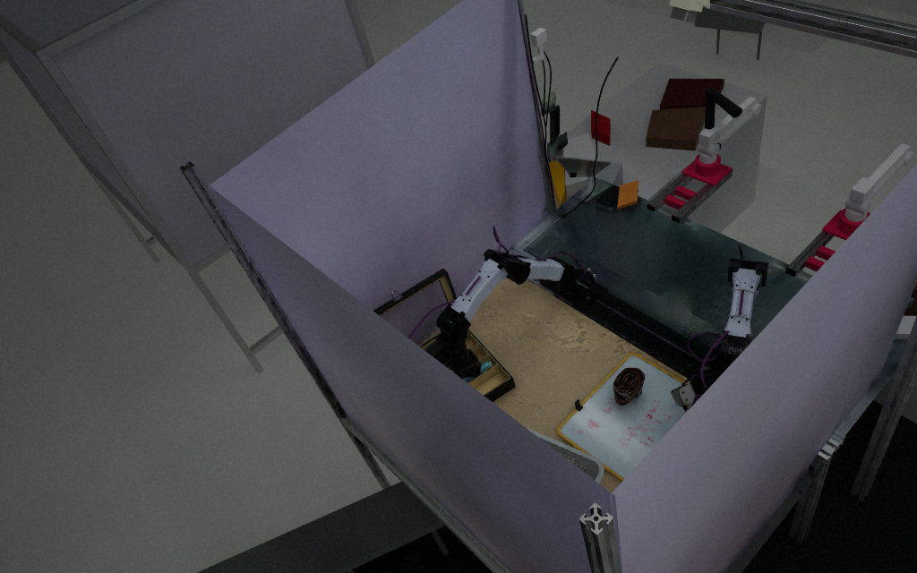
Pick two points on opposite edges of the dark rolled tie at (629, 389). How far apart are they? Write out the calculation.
True size ≈ 9.8 cm
Edge pixels: (629, 368), (629, 402)
Size in the image = 402 - 368 = 34 px
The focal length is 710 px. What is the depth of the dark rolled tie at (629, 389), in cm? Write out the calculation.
Distance = focal length · true size / size in the image = 710 · 9.8 / 34 = 204.6 cm
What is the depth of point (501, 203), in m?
2.403
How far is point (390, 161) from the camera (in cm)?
193.9
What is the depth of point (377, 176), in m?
1.925
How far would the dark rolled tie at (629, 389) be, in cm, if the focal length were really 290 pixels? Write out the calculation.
Distance = focal length · true size / size in the image = 290 · 9.8 / 34 = 83.6 cm
